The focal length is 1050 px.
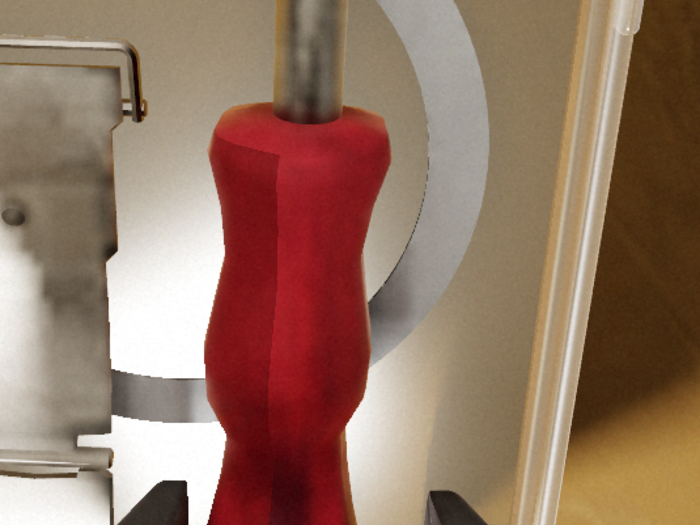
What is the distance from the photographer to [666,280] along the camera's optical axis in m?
0.108

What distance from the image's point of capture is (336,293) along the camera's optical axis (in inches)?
3.51

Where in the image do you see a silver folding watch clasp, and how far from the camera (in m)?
(33, 174), 0.093 m

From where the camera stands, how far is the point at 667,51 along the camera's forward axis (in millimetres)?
97

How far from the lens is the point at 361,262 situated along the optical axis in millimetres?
92

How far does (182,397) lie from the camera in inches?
4.31

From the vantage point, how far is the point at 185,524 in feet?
0.360

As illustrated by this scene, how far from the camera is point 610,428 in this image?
0.380 ft

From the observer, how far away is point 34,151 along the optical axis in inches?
3.62

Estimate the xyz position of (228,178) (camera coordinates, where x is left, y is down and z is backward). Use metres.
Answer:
(0.010, -0.007, -0.084)
